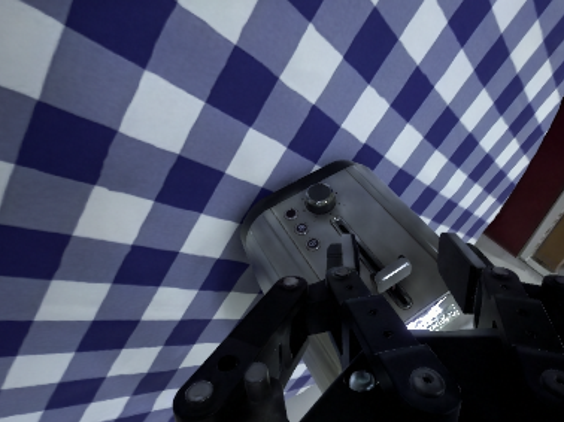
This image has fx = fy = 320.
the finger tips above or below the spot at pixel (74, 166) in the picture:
below
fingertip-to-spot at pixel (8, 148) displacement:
0.22 m left; 0.05 m up; 0.03 m forward
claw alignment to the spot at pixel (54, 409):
0.31 m left; 0.22 m down
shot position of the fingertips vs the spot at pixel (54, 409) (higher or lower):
higher
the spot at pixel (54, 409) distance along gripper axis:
0.08 m
